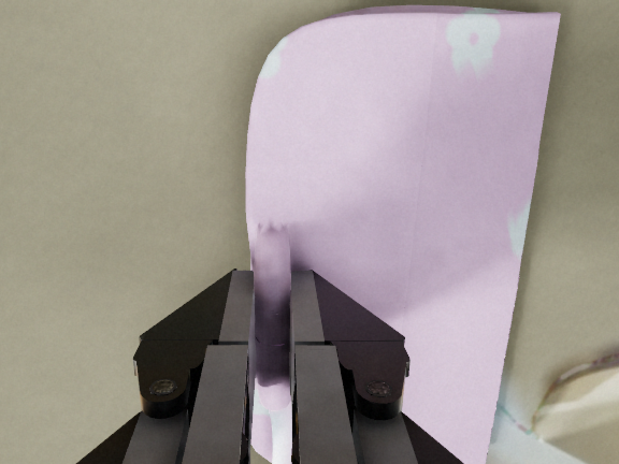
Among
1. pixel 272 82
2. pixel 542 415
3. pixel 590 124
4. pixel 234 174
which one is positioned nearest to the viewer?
pixel 272 82

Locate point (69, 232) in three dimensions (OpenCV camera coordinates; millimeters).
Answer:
(-71, 0, 148)

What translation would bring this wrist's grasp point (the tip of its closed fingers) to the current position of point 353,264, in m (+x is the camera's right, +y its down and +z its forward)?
(0.022, -0.014, 0.005)

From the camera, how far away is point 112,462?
0.256ft

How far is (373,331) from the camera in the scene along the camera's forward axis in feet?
0.357

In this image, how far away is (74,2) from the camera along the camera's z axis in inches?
5.10

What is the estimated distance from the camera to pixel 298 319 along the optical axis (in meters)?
0.112

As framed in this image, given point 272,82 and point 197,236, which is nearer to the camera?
point 272,82

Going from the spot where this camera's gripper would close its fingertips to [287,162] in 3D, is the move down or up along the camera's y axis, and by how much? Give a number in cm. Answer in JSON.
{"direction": "up", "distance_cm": 4.1}

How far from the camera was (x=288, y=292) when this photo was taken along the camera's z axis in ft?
0.413

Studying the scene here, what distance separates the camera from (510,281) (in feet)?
0.554

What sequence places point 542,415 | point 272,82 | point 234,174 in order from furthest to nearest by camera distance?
point 542,415
point 234,174
point 272,82

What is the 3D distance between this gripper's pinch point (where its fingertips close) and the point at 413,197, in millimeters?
51

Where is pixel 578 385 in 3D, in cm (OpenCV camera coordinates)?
(10.7, 6.1, 21.3)

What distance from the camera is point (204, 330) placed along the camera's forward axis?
0.107 meters

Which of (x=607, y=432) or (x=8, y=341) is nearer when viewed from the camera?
(x=8, y=341)

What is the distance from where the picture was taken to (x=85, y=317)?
0.516ft

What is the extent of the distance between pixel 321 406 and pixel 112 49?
0.108m

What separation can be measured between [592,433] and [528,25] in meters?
0.172

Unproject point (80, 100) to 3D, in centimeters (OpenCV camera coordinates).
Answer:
(-6.3, -3.6, 13.7)

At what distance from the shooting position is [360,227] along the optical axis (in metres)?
0.142

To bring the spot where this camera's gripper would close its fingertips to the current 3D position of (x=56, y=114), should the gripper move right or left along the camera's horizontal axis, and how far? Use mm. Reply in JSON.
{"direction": "left", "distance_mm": 59}

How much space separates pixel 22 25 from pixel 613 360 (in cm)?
23.6

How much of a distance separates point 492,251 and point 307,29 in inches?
3.42

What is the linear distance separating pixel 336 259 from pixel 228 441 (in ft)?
0.241

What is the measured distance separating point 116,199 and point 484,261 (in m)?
0.112

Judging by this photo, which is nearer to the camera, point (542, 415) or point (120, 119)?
point (120, 119)
